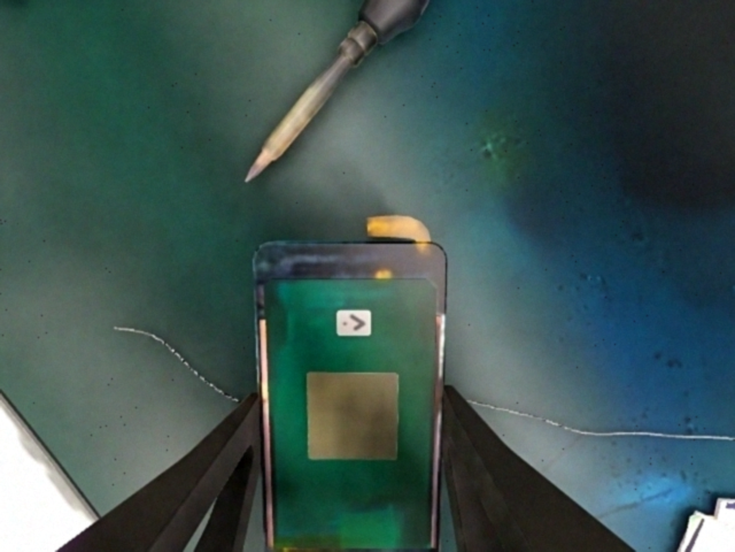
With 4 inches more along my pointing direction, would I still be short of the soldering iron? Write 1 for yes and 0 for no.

0

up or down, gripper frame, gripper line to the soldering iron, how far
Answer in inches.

Go 3.7 inches up.

